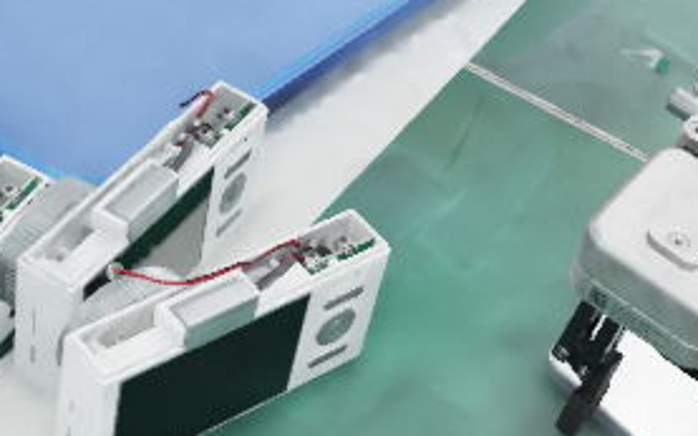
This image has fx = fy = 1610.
The spot at pixel <202, 195> and the spot at pixel <81, 49>: which one is nearer to the camera?
Answer: the spot at pixel <202, 195>
The spot at pixel <595, 260> and the spot at pixel <492, 263>: which one is nearer to the camera?
Answer: the spot at pixel <595, 260>
The spot at pixel <84, 170> and the spot at pixel <235, 323>: which one is nearer to the camera?
Answer: the spot at pixel <235, 323>
